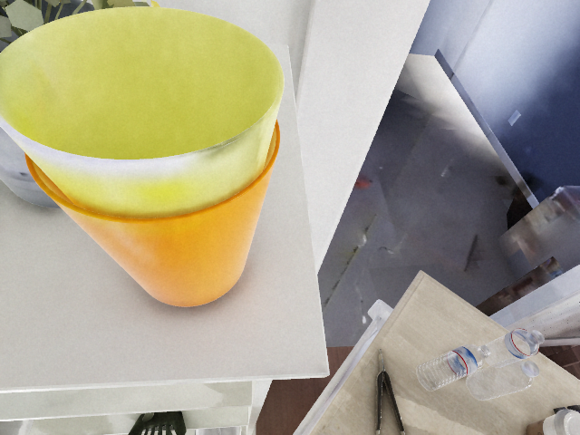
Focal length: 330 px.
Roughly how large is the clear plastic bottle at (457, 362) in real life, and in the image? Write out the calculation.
Physical size ≈ 19.5 cm
Endpoints: (418, 380), (486, 350)
Apparent size = √((486 − 418)² + (380 − 350)²) = 74 px
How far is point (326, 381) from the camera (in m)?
1.640
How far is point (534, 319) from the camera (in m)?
1.432
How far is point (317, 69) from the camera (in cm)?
38.2
